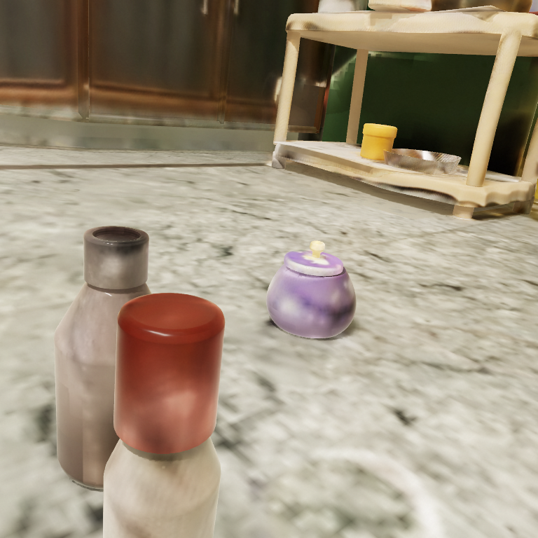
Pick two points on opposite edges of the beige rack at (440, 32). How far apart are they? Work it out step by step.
Real size ≈ 41.2 cm
Edge pixels: (404, 11), (404, 194)
Size in pixels = 194 − 11 = 183 px
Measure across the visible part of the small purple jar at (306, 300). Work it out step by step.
Real size ≈ 9.1 cm
Edge pixels: (266, 299), (356, 303)
Size in pixels = √((356 − 266)² + (303 − 299)²) = 90 px
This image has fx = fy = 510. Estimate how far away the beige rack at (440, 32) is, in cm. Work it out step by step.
Depth = focal length × real size ÷ size in pixels = 510 × 41.2 ÷ 183 = 114.8 cm
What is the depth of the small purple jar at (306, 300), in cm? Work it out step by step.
Depth = focal length × real size ÷ size in pixels = 510 × 9.1 ÷ 90 = 51.6 cm
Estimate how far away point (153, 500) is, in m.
0.173
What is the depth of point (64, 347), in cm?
26.5
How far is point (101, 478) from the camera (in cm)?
28.3
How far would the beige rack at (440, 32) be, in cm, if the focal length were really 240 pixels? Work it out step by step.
Depth = focal length × real size ÷ size in pixels = 240 × 41.2 ÷ 183 = 54.0 cm
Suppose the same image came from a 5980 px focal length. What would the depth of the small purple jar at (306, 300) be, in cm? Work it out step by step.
Depth = focal length × real size ÷ size in pixels = 5980 × 9.1 ÷ 90 = 604.6 cm
